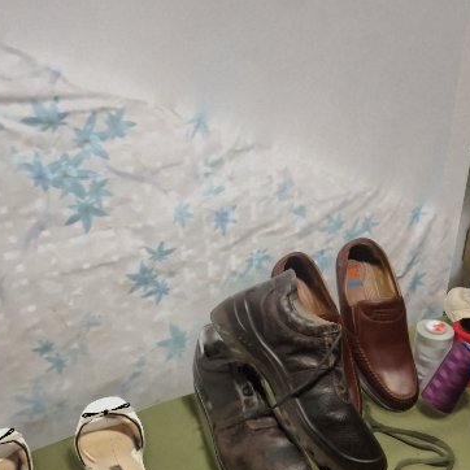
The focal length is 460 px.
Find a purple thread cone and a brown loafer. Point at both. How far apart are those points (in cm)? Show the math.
Purple thread cone: pixel (451, 386), depth ≈ 65.5 cm
Brown loafer: pixel (360, 273), depth ≈ 81.4 cm
Difference across the image ≈ 17.8 cm
Depth difference = 81.4 − 65.5 = 15.9 cm
Total distance = √(difference across the image² + depth difference²) = √(17.8² + 15.9²) = 23.9 cm
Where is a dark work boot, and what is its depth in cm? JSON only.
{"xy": [257, 322], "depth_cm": 58.3}
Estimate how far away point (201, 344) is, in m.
0.687
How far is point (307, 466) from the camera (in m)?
0.548
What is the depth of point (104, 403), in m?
0.675
